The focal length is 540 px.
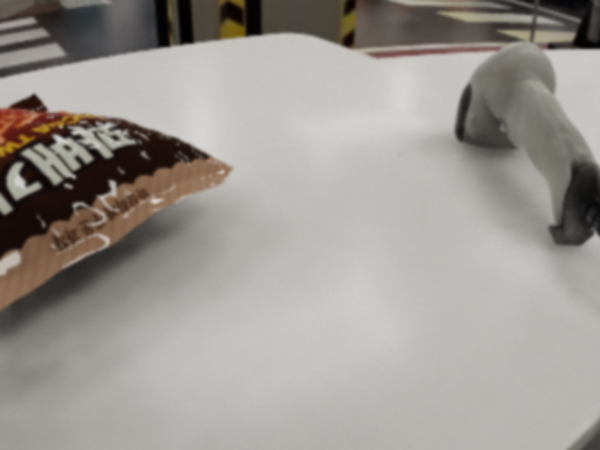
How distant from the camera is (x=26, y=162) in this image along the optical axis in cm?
21.6

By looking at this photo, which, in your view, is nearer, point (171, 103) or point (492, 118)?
point (492, 118)

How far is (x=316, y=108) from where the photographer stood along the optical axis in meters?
0.451

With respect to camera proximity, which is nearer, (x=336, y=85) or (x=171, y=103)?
(x=171, y=103)

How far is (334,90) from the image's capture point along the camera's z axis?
49.8 cm

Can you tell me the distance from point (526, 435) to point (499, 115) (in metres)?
0.239

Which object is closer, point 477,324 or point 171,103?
point 477,324

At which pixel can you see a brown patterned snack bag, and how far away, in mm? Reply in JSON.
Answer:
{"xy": [19, 155], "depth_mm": 219}

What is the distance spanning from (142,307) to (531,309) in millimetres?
180

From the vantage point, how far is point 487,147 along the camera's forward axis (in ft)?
1.307

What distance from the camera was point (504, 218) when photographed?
31.4cm

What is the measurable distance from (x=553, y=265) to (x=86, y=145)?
0.810 feet

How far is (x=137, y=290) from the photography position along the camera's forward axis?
0.233 m

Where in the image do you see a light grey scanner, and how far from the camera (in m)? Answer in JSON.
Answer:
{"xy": [514, 110], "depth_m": 0.338}

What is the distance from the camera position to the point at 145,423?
17.2cm

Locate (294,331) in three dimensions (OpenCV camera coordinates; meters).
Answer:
(-0.002, 0.043, 0.220)

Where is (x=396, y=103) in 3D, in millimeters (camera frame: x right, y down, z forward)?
(90, -107, 477)

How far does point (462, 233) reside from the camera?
0.969 ft

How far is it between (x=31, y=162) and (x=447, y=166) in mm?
269
